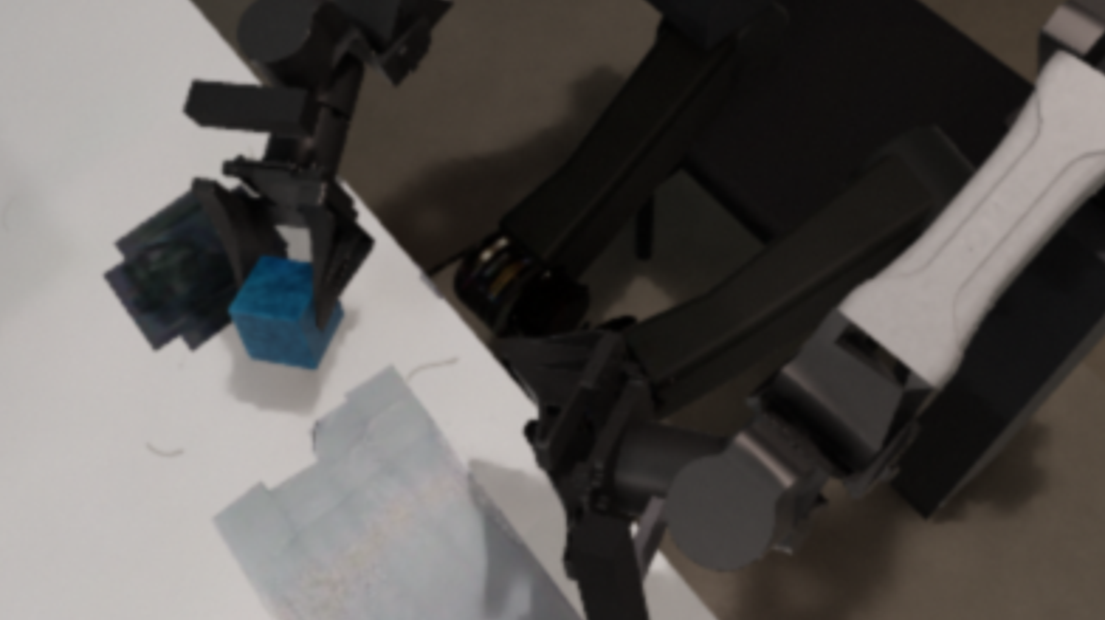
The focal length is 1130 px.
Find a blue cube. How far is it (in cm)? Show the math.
Location: (280, 322)
Endpoints: (240, 291), (332, 337)
Apparent size = √((332 − 240)² + (337 − 291)²) = 103 px
True size ≈ 7.9 cm
Depth = focal length × true size ÷ apparent size = 1130 × 7.9 ÷ 103 = 86.7 cm
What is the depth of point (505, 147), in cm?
196.7
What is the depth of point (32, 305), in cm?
102.1
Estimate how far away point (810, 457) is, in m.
0.593
